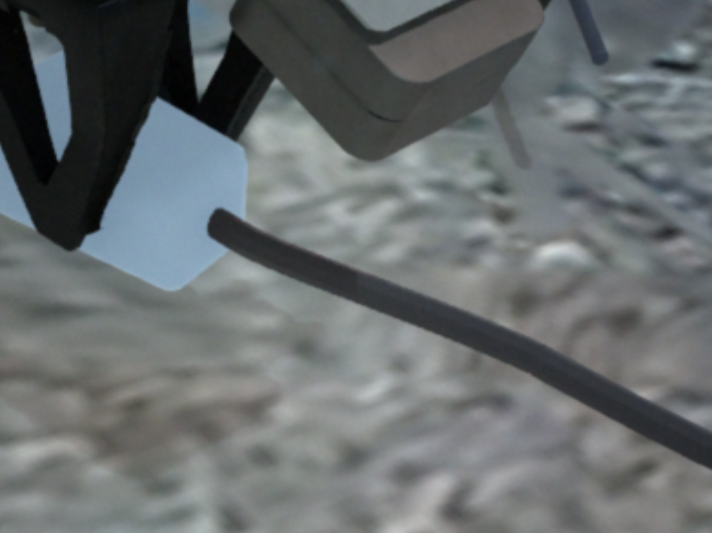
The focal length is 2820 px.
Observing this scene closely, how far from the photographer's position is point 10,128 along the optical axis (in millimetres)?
576

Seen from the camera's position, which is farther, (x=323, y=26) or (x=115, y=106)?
(x=115, y=106)

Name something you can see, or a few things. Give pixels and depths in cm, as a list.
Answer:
- black power cable (408,310): 56.4 cm

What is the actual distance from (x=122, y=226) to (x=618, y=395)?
11.1cm

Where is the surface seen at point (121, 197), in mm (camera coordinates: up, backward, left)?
(14, -578, 48)

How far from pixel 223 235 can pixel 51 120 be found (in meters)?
0.045

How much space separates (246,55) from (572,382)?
0.327 ft

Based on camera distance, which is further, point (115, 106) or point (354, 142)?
point (115, 106)

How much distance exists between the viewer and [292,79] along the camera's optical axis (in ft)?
1.663

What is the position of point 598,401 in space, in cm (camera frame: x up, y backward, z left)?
(-2.6, -54.5, -4.7)

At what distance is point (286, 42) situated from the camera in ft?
1.655

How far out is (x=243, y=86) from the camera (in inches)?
23.15

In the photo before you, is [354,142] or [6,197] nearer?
[354,142]

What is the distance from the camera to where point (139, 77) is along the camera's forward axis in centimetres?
54.3

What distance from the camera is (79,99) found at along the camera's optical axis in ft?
1.793

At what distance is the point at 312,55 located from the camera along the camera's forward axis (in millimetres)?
501

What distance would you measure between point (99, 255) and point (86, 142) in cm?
3.9

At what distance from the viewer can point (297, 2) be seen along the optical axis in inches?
19.60
